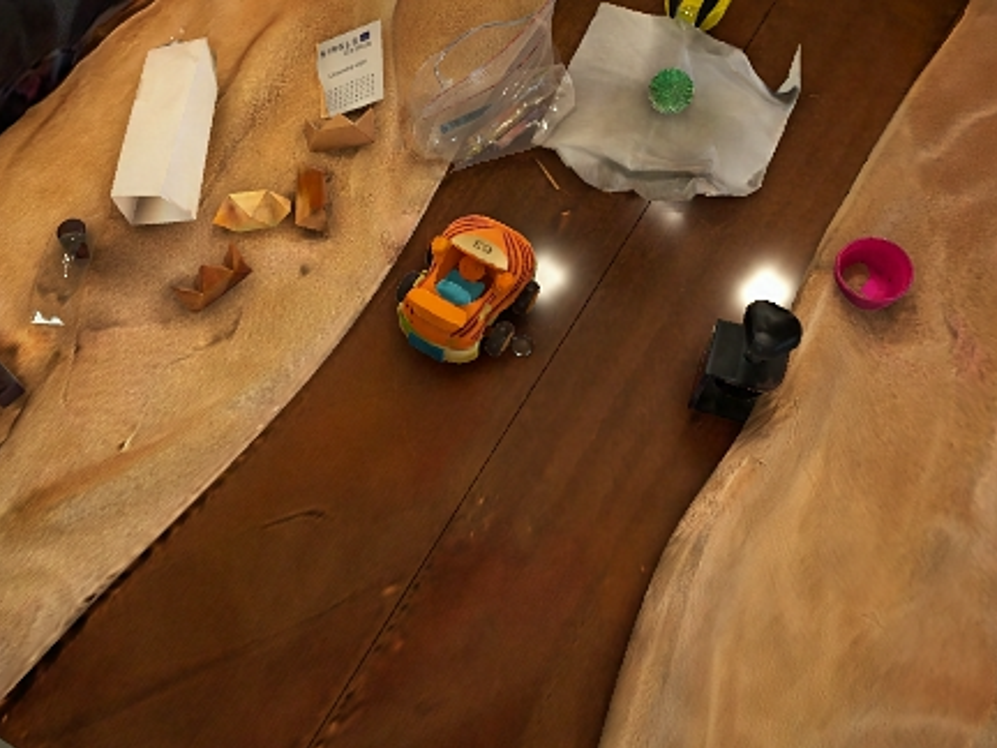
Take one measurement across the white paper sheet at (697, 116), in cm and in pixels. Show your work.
Actual size ≈ 18.6 cm
Opposite edges: (572, 89), (782, 135)
Size in pixels = √((782 − 572)² + (135 − 89)²) = 215 px
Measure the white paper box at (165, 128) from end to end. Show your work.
Actual size ≈ 16.5 cm
Opposite edges: (150, 223), (181, 39)
Size in pixels = √((181 − 150)² + (223 − 39)²) = 187 px
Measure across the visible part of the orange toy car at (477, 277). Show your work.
Actual size ≈ 11.9 cm
Opposite edges: (427, 355), (509, 228)
Size in pixels = √((509 − 427)² + (355 − 228)²) = 151 px
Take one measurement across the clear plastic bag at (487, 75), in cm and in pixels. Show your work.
Actual size ≈ 10.7 cm
Opposite edges: (473, 27), (510, 154)
Size in pixels = √((510 − 473)² + (154 − 27)²) = 132 px
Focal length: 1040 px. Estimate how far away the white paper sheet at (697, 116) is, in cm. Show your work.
Distance from the camera = focal length × actual size / size in pixels = 1040 × 18.6 / 215 = 90.0 cm
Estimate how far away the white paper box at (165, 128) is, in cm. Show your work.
Distance from the camera = focal length × actual size / size in pixels = 1040 × 16.5 / 187 = 91.8 cm
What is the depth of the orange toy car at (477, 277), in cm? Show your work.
Distance from the camera = focal length × actual size / size in pixels = 1040 × 11.9 / 151 = 82.0 cm
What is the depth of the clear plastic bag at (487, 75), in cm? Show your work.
Distance from the camera = focal length × actual size / size in pixels = 1040 × 10.7 / 132 = 84.3 cm
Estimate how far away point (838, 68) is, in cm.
93.4
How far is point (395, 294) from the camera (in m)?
0.860
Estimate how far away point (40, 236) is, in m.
0.875
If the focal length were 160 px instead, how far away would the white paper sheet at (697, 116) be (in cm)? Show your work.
Distance from the camera = focal length × actual size / size in pixels = 160 × 18.6 / 215 = 13.8 cm
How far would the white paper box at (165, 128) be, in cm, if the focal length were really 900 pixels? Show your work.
Distance from the camera = focal length × actual size / size in pixels = 900 × 16.5 / 187 = 79.4 cm
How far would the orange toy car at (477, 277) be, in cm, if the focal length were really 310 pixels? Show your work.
Distance from the camera = focal length × actual size / size in pixels = 310 × 11.9 / 151 = 24.4 cm
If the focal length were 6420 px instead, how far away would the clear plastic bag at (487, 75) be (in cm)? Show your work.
Distance from the camera = focal length × actual size / size in pixels = 6420 × 10.7 / 132 = 520.4 cm
